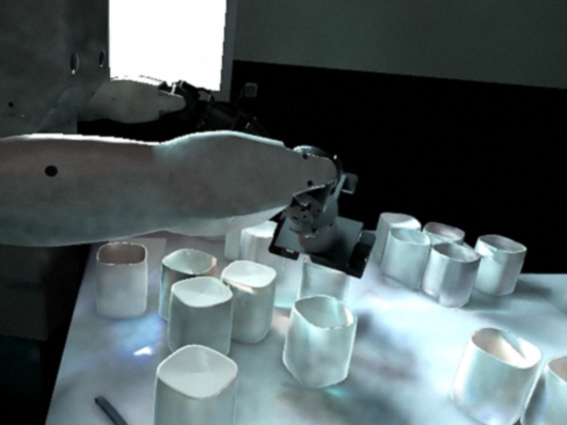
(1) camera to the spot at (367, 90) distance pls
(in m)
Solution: 1.96 m
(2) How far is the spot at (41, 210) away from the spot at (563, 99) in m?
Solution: 2.37 m
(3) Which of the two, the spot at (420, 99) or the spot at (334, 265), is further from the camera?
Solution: the spot at (420, 99)
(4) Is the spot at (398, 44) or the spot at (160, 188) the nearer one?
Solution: the spot at (160, 188)
